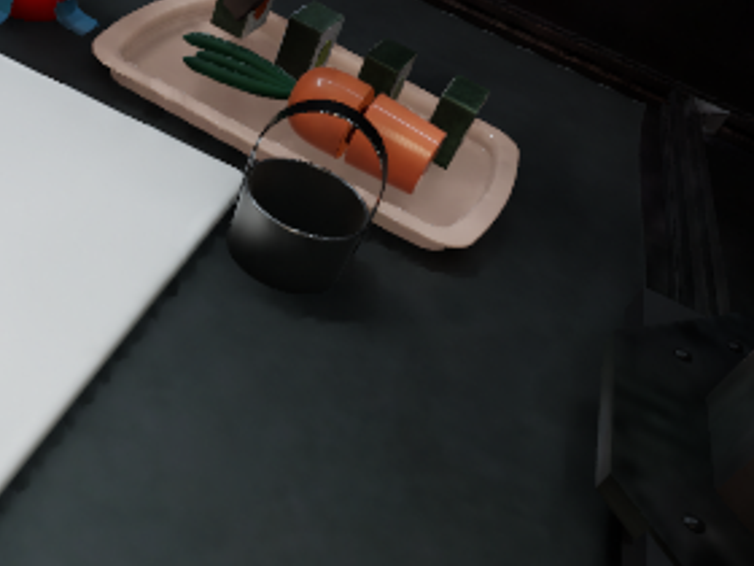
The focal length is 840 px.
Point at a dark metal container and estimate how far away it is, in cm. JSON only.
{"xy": [284, 184], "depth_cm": 37.5}
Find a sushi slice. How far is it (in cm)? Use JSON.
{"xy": [469, 95], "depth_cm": 45.2}
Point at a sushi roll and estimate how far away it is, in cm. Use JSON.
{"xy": [232, 28], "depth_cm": 47.3}
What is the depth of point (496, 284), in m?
0.406
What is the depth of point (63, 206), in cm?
33.3
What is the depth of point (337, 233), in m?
0.378
